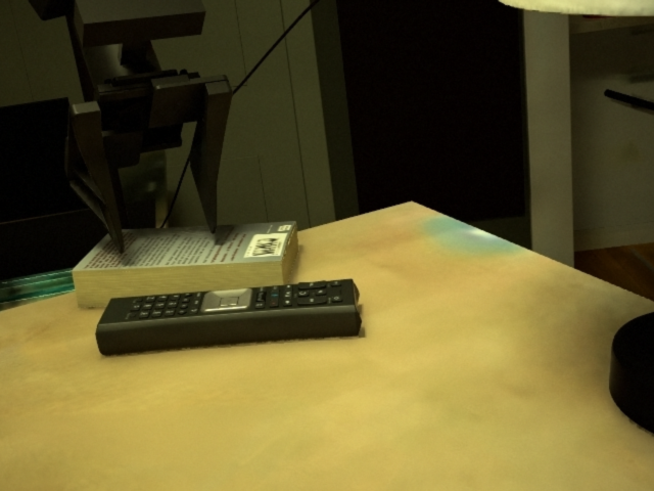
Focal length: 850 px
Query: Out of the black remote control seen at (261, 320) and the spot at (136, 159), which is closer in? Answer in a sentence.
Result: Of the black remote control seen at (261, 320) and the spot at (136, 159), the one in front from the camera's view is the black remote control seen at (261, 320).
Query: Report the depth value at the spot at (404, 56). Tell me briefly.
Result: From the lens, the spot at (404, 56) is about 2348mm away.
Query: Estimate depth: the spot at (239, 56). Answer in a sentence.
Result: The distance from the camera to the spot at (239, 56) is 2343mm.
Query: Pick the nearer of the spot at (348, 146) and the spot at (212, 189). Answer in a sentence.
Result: Comparing how far the spot at (348, 146) and the spot at (212, 189) are from the camera, the nearer is the spot at (212, 189).
